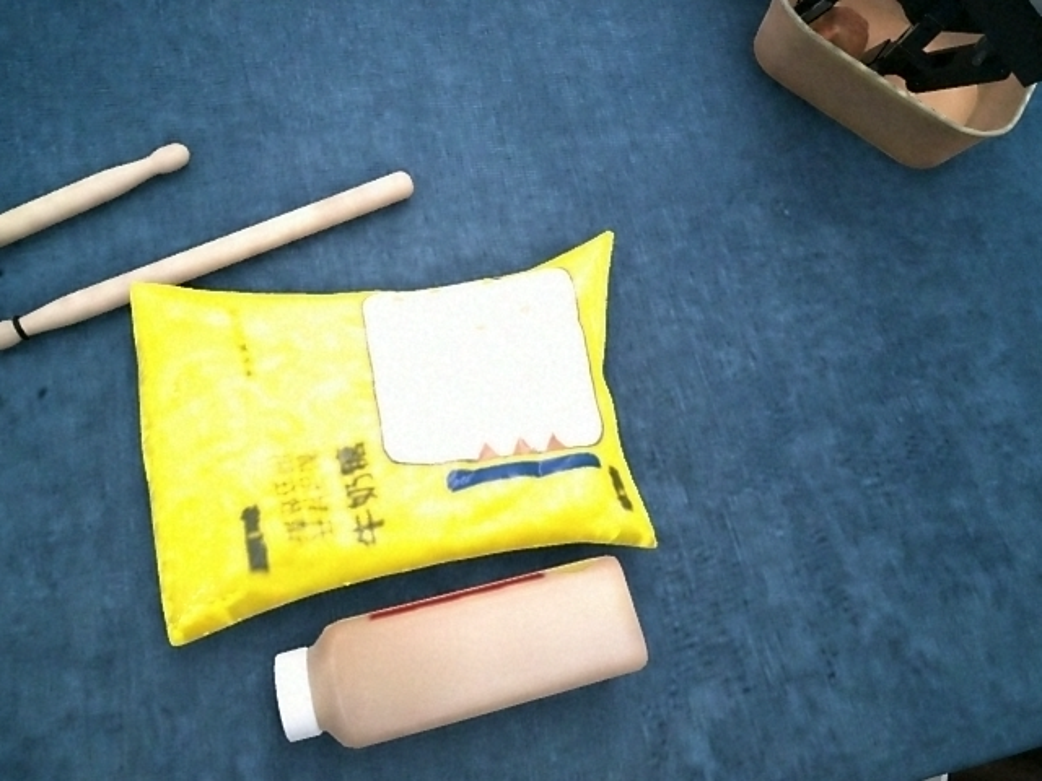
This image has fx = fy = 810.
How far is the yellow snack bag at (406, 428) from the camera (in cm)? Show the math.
True size ≈ 22.5 cm
Opposite edges: (144, 465), (611, 400)
Size in the image = √((611 - 144)² + (465 - 400)²) = 472 px
Distance = focal length · true size / size in the image = 810 · 22.5 / 472 = 38.6 cm
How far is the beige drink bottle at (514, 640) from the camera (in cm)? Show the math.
True size ≈ 14.9 cm
Opposite edges: (311, 694), (634, 609)
Size in the image = √((634 - 311)² + (694 - 609)²) = 334 px
Distance = focal length · true size / size in the image = 810 · 14.9 / 334 = 36.1 cm
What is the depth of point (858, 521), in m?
0.461
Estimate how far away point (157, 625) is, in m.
0.390
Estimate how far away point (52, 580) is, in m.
0.388
